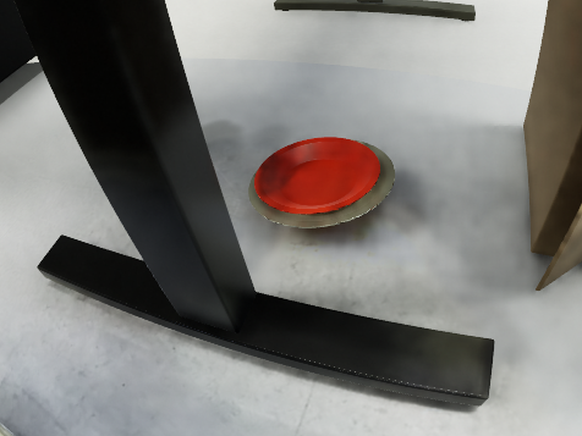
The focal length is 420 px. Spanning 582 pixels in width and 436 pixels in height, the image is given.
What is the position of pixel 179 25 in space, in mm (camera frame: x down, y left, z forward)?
(-630, 368, 1228)

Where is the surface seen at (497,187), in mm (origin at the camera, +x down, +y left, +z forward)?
(-43, -313, 578)

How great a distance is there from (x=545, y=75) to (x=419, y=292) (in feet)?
1.22

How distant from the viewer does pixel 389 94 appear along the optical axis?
30.70 inches

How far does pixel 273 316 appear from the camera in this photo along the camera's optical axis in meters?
0.44

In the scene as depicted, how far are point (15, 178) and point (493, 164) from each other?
3.055 feet

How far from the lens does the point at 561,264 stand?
0.42 m

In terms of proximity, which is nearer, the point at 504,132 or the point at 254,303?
the point at 254,303

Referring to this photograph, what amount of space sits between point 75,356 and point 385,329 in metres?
0.39

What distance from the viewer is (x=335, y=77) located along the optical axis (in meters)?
0.85

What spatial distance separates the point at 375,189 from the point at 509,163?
0.839 feet

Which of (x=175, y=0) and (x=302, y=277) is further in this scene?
(x=175, y=0)

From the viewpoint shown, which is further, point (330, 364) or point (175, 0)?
point (175, 0)

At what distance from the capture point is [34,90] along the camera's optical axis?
1068 mm

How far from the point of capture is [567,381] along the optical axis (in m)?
0.37

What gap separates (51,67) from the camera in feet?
0.73

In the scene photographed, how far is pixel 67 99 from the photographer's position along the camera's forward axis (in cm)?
24.2

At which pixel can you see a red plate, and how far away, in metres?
(314, 182), 0.596 metres
